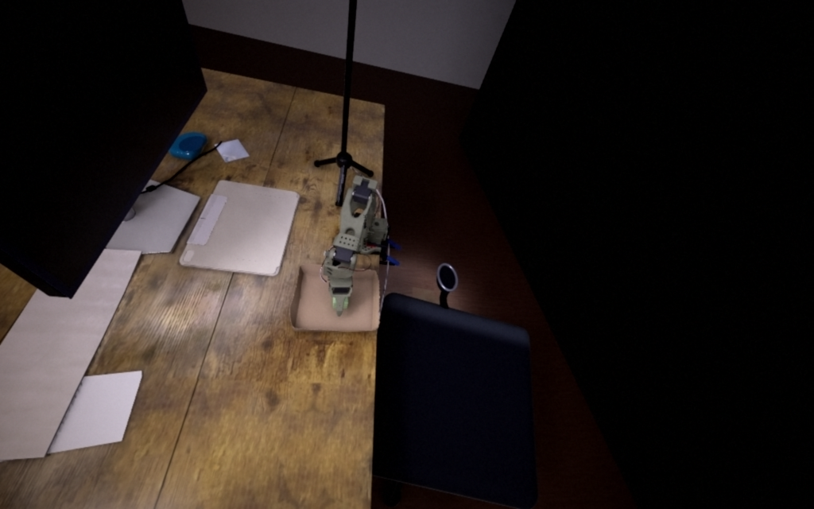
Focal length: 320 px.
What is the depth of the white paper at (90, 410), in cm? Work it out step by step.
Real span ≈ 10.6 cm
Edges: (71, 401), (125, 427)
Span in the image = sqrt((125 - 71)^2 + (427 - 401)^2) = 60 px
Distance = focal length * real span / span in the image = 320 * 10.6 / 60 = 56.5 cm
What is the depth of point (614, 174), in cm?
122.3
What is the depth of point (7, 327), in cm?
60.0
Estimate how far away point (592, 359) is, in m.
1.373
